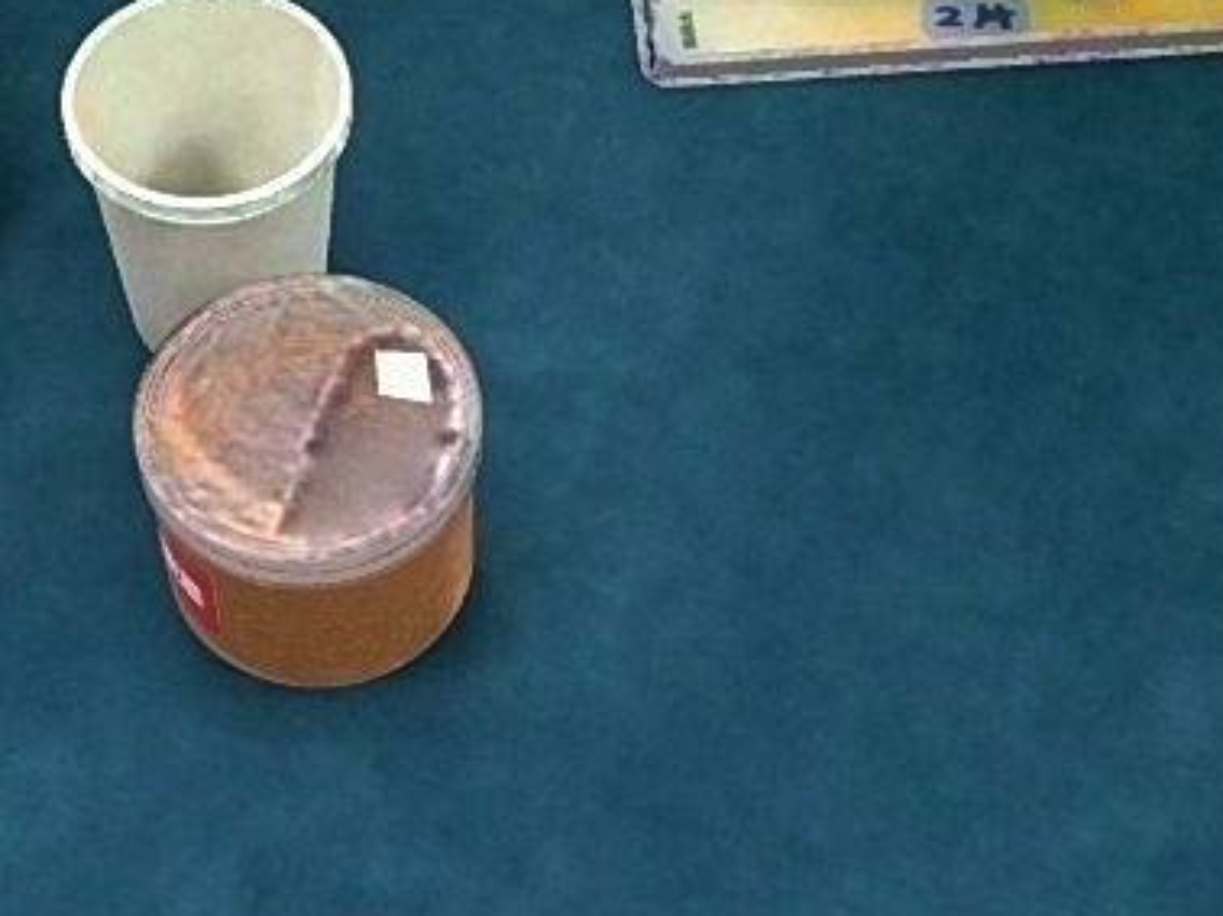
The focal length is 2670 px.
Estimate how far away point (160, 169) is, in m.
0.736
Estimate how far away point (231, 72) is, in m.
0.714
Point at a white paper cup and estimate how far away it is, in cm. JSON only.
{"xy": [228, 173], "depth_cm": 74.6}
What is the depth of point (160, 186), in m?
0.741
